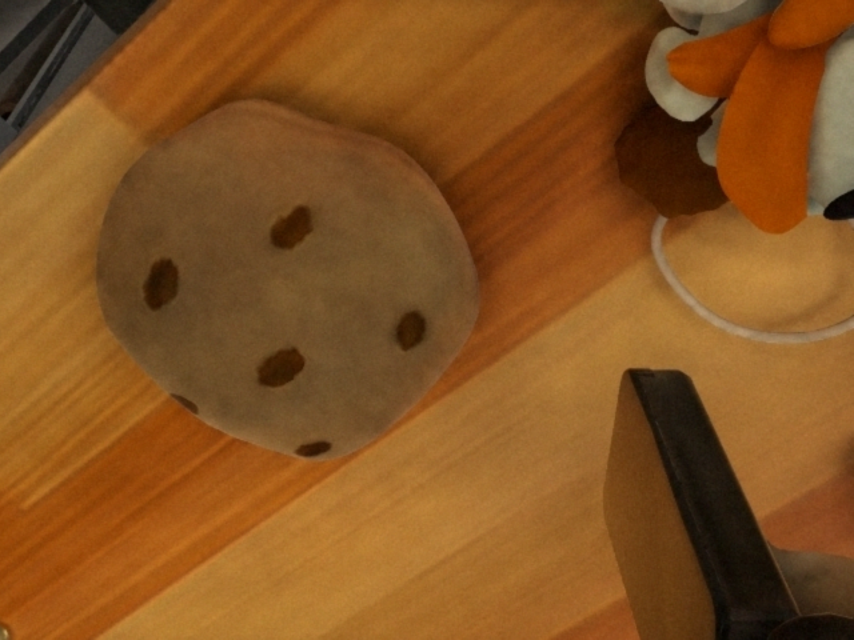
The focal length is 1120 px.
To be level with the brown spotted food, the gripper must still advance 10 mm.
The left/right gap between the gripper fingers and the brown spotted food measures 3 mm left.
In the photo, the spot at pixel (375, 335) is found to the right of the gripper.
